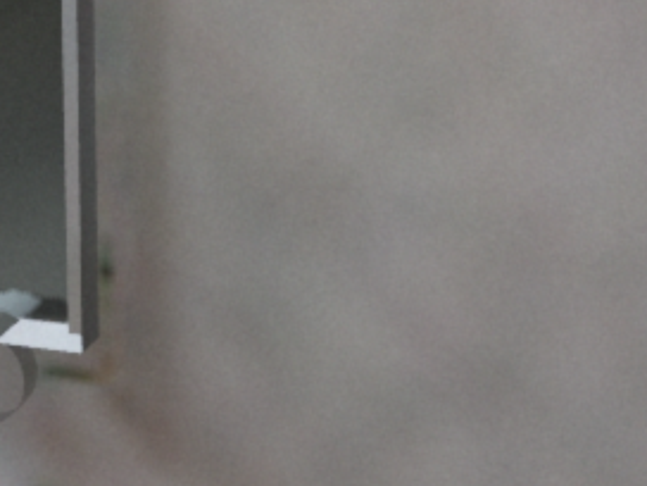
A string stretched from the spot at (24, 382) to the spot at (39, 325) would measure 1.1 cm.
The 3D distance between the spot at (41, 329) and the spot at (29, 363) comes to 0.6 cm.
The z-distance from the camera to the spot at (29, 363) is 78.8 cm.
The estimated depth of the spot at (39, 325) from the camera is 79.0 cm.
